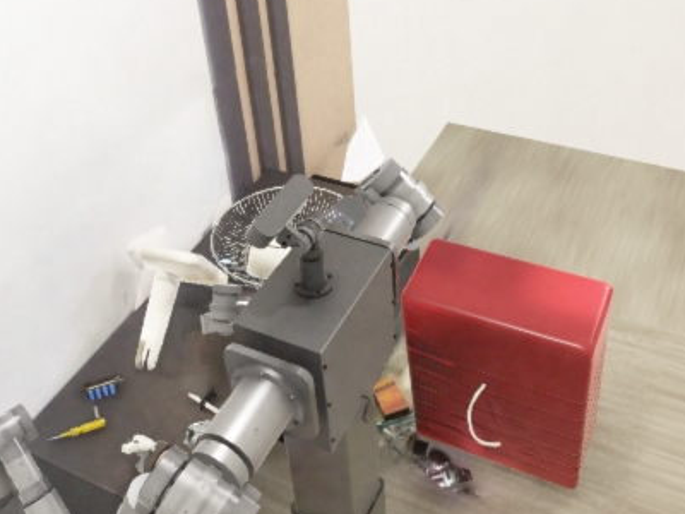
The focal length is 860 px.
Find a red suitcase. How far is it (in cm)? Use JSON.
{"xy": [478, 336], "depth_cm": 228.3}
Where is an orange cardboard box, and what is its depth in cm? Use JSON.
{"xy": [387, 391], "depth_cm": 296.6}
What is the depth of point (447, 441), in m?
2.732
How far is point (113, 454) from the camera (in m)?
1.911
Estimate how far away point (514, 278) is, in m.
2.323
